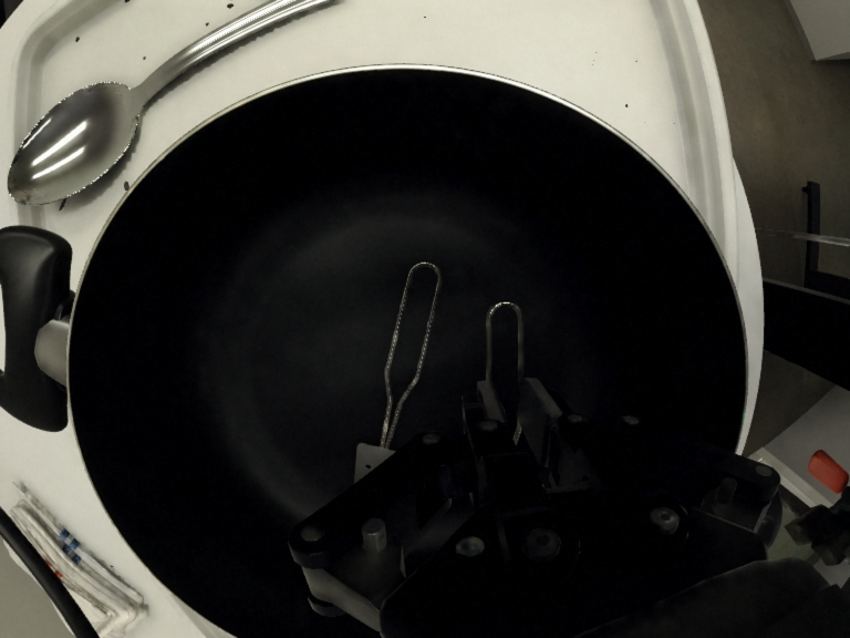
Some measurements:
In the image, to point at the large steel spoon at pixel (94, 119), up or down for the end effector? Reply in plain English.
To face the large steel spoon at pixel (94, 119) head-on, the arm should shift in its camera frame up.

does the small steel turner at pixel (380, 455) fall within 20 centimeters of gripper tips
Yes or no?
Yes.

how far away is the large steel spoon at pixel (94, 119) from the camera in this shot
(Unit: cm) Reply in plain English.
Measured from the camera, the large steel spoon at pixel (94, 119) is 15.7 centimeters away.

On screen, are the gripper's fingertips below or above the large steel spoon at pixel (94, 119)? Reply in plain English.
In the 2D image, the gripper's fingertips are below the large steel spoon at pixel (94, 119).

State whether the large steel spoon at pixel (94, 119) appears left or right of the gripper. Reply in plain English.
To line up with the large steel spoon at pixel (94, 119), the gripper must shift left.

